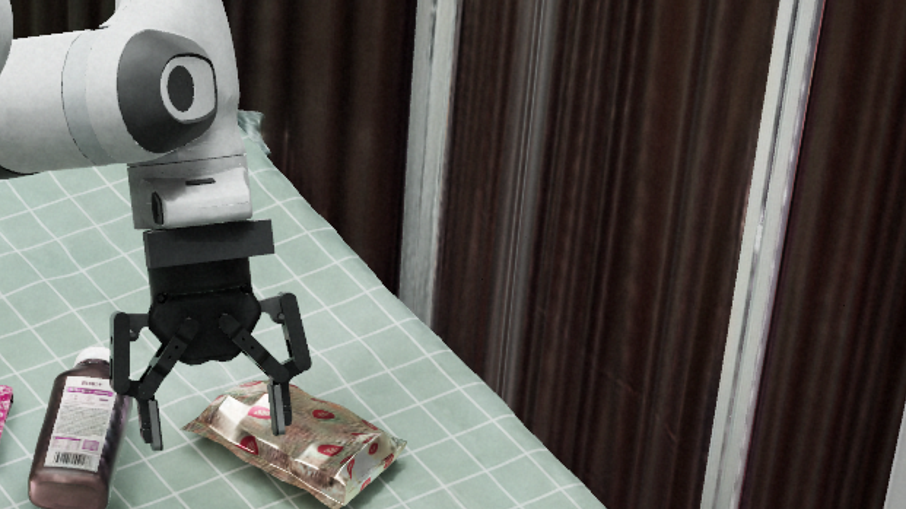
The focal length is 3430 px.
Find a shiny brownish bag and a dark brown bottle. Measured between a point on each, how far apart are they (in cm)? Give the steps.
Shiny brownish bag: at (324, 449), depth ≈ 266.7 cm
Dark brown bottle: at (64, 438), depth ≈ 265.0 cm
Difference in the image plane ≈ 20.1 cm
Depth difference = 266.7 - 265.0 = 1.7 cm
Straight-line distance = √(difference in the image plane² + depth difference²) = √(20.1² + 1.7²) = 20.2 cm
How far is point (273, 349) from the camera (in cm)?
281.2
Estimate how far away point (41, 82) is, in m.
2.397
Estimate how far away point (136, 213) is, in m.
2.493
